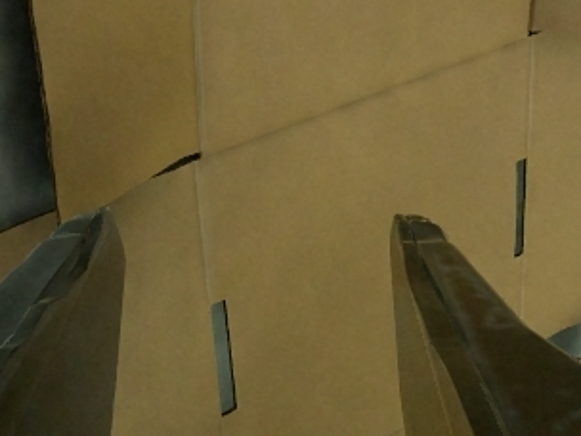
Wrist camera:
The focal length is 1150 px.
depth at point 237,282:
26 centimeters
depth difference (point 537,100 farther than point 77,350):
19 centimeters
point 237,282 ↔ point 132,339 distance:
3 centimeters
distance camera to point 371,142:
27 centimeters
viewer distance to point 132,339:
24 centimeters
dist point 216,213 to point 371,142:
5 centimeters
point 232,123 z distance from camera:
24 centimeters
